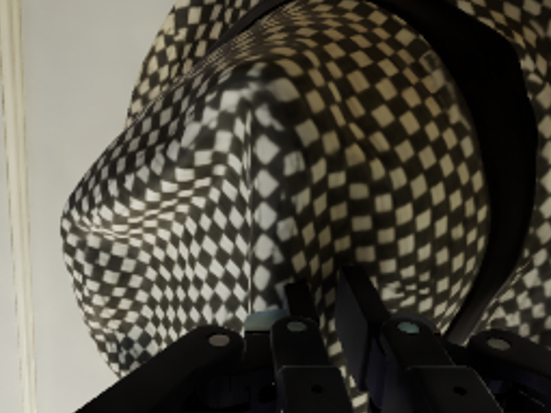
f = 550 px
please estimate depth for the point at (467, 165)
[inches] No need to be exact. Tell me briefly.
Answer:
Along the camera's viewing axis, the point at (467, 165) is 7 in out.
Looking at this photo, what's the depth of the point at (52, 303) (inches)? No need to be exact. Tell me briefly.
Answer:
The distance between the lens and the point at (52, 303) is 20 in.
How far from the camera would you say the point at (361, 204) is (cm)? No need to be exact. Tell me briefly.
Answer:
The camera is separated from the point at (361, 204) by 17 cm.
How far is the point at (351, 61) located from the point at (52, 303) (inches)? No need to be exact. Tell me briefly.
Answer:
The real-world distance between the point at (351, 61) and the point at (52, 303) is approximately 17 in.
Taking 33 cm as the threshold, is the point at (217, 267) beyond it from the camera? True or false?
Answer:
False
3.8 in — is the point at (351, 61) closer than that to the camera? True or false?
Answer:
False
